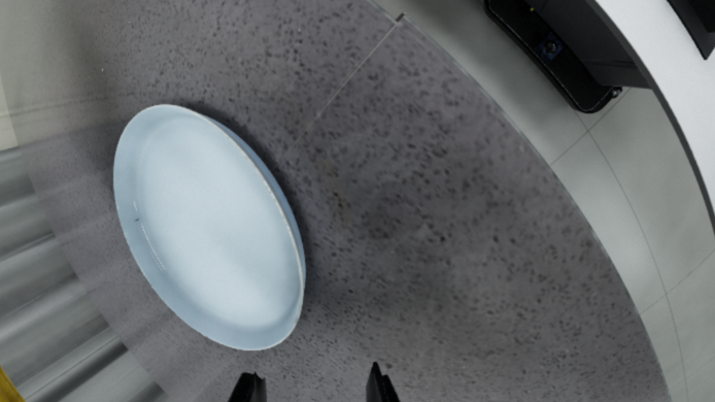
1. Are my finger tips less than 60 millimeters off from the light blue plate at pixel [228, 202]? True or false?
false
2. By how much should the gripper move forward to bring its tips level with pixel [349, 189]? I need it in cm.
Pixel [349, 189]: 6.2 centimeters.
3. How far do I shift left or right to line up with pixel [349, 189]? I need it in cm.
1.4 centimeters right or so.
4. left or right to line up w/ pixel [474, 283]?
Right, I think.
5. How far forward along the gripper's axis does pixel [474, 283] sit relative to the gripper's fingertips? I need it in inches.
1.4 inches along the approach axis.
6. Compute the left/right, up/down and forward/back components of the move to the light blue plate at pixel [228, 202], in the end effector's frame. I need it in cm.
The gripper should go 5.3 centimeters left, 3.8 centimeters up and 9.0 centimeters forward.
